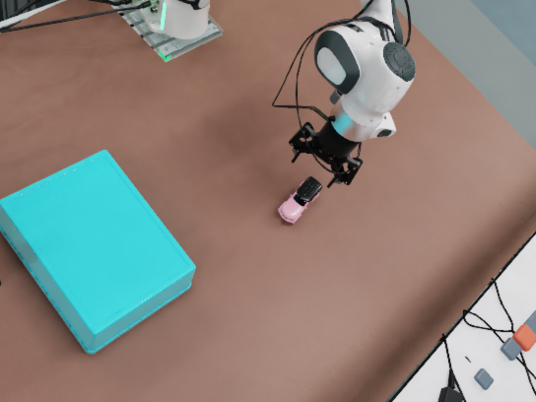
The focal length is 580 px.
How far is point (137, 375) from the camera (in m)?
1.096
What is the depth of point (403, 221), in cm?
145.5
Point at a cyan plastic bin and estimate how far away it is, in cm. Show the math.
Pixel: (127, 271)
Opposite edges: (47, 177), (146, 317)
Apparent size = sqrt((146 - 47)**2 + (317 - 177)**2) = 171 px
Physical size ~ 32.6 cm
Depth = focal length * physical size / apparent size = 580 * 32.6 / 171 = 110.6 cm
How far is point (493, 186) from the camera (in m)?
1.605
